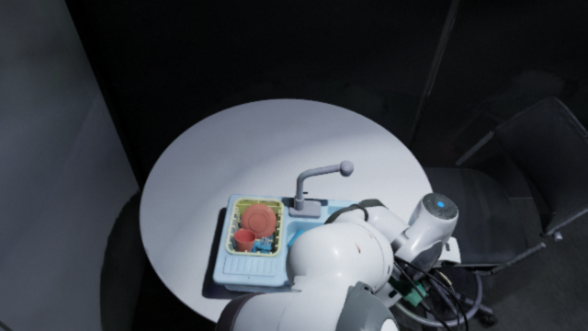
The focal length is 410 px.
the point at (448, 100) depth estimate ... 2.0 m.
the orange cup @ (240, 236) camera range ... 1.1 m.
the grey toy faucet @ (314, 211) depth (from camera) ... 1.1 m.
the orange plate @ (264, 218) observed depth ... 1.1 m.
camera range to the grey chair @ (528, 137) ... 1.5 m.
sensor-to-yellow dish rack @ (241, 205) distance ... 1.1 m.
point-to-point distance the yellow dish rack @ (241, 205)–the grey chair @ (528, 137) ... 1.1 m.
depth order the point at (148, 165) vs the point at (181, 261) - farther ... The point at (148, 165).
